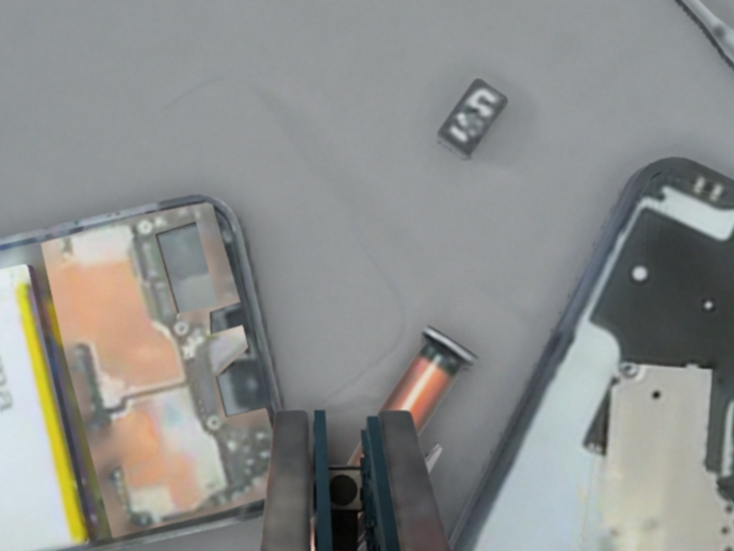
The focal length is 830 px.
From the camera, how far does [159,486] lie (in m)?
0.18

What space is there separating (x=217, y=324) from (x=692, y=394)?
0.343ft

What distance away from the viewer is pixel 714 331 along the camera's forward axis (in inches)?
7.59

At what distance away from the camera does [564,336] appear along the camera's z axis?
185 mm

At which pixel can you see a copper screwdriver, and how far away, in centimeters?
(414,382), 17.9 centimeters

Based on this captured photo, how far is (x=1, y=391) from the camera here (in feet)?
0.58

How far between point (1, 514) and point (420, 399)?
0.10 m

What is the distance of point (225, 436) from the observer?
0.591 feet

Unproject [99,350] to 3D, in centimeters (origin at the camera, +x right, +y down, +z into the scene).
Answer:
(-5.9, 1.6, 17.9)

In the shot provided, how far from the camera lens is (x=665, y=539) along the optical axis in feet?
0.60

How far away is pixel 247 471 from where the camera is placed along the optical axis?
18.0 cm

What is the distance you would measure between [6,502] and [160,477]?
0.112ft

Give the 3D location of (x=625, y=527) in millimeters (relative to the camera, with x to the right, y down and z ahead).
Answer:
(56, 55, 184)

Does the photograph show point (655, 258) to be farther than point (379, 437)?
Yes

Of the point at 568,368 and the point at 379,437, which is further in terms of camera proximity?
the point at 568,368

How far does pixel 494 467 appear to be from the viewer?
183 millimetres

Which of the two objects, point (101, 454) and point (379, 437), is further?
point (101, 454)
